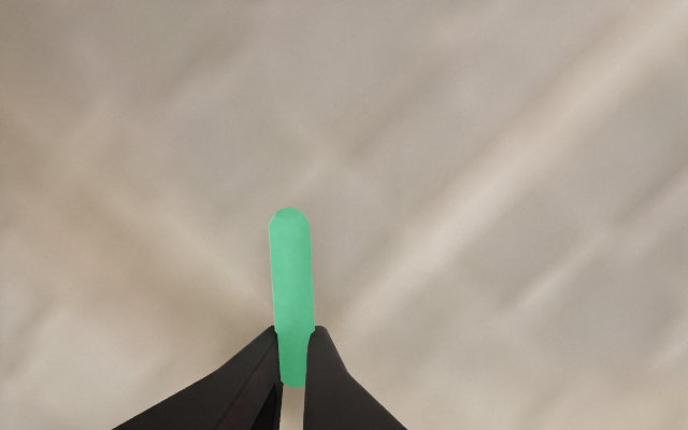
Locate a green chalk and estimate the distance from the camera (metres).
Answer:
(290,230), 0.102 metres

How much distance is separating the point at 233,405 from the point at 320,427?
0.63 inches

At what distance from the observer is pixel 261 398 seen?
0.321ft

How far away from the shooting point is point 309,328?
0.115m

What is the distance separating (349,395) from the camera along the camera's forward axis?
0.080 m

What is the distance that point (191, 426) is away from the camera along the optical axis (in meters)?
0.069

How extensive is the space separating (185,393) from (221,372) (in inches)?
0.41

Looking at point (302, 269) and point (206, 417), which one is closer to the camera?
point (206, 417)

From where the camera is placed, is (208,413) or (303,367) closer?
(208,413)

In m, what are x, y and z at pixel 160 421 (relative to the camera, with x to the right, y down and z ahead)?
(-0.025, 0.029, 0.070)

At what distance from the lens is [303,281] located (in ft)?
0.356

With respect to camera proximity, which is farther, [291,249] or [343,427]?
[291,249]

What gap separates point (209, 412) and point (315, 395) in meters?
0.016

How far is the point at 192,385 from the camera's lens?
8.4cm

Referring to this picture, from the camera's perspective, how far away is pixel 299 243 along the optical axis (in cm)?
10.4

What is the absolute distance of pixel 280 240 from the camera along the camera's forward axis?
0.103 metres

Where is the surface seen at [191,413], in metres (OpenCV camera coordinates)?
(-0.022, 0.029, 0.073)
